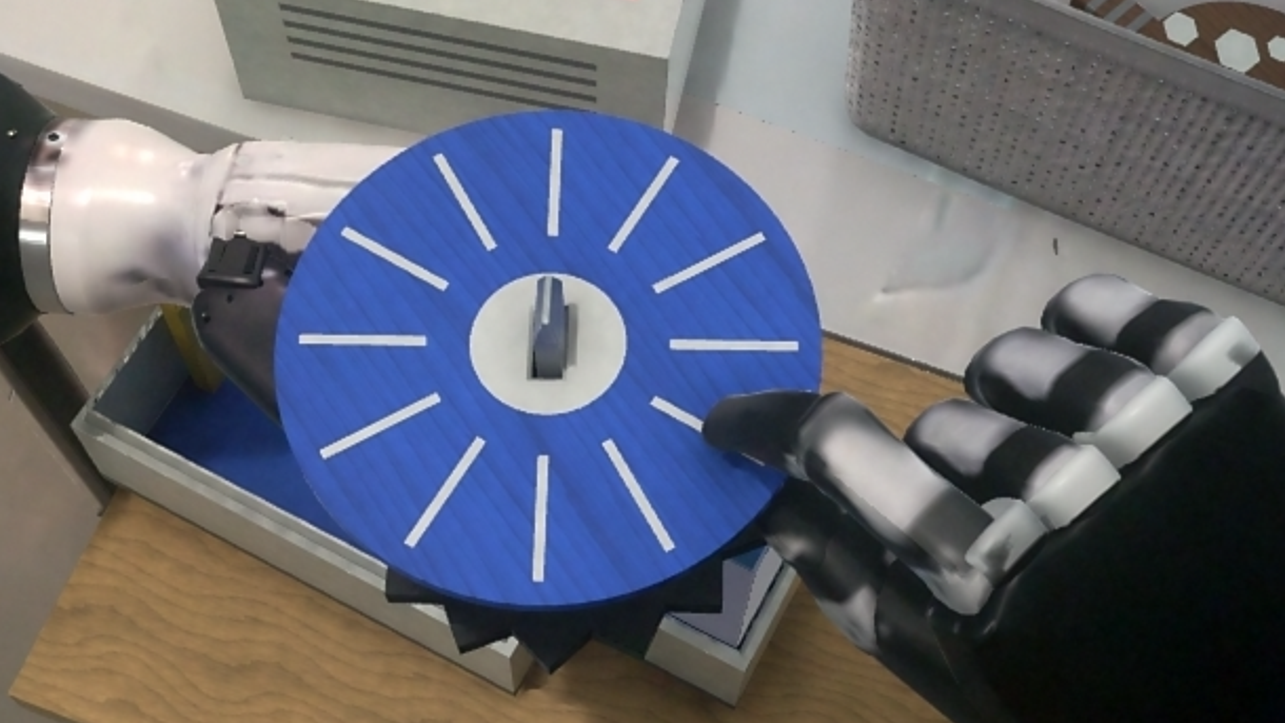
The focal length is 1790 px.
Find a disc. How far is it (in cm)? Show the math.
Location: (687, 256)
Edges: (274, 360), (821, 360)
Apparent size = 821 - 274 = 547 px
Actual size ≈ 11.1 cm
Distance = focal length * actual size / apparent size = 1790 * 11.1 / 547 = 36.3 cm
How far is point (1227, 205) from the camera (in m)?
0.645
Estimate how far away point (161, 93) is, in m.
0.722
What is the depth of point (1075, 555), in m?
0.300
